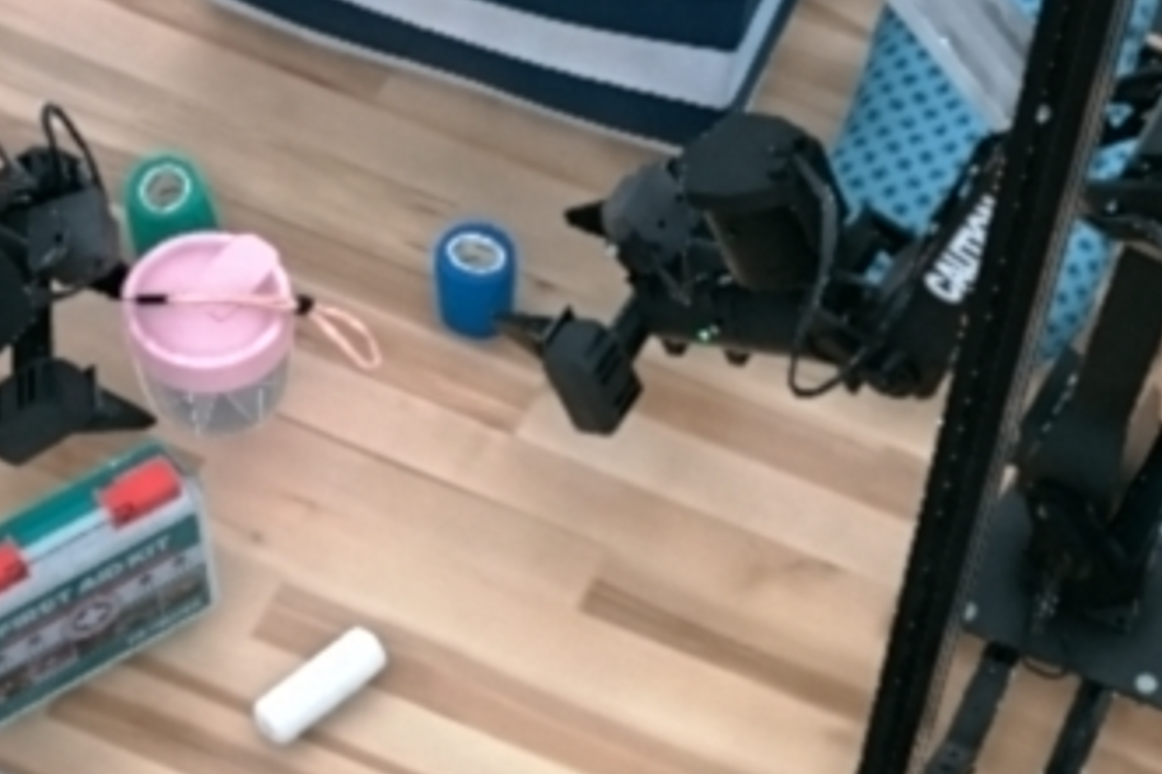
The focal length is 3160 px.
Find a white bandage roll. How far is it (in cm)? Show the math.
Location: (362, 663)
Edge pixels: (263, 729), (377, 641)
Size in the image = √((377 - 263)² + (729 - 641)²) = 144 px
True size ≈ 7.6 cm
Depth = focal length × true size / size in the image = 3160 × 7.6 / 144 = 166.8 cm
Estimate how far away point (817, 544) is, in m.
1.786
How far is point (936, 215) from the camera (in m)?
1.571
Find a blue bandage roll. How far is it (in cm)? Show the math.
Location: (470, 246)
Edge pixels: (476, 225), (476, 338)
Size in the image = 338 - 225 = 113 px
True size ≈ 6.6 cm
Depth = focal length × true size / size in the image = 3160 × 6.6 / 113 = 184.6 cm
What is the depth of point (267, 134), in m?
1.889
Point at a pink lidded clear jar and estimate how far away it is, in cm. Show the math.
Location: (243, 344)
Edge pixels: (195, 234), (278, 405)
Size in the image = √((278 - 195)² + (405 - 234)²) = 190 px
True size ≈ 10.4 cm
Depth = focal length × true size / size in the image = 3160 × 10.4 / 190 = 173.0 cm
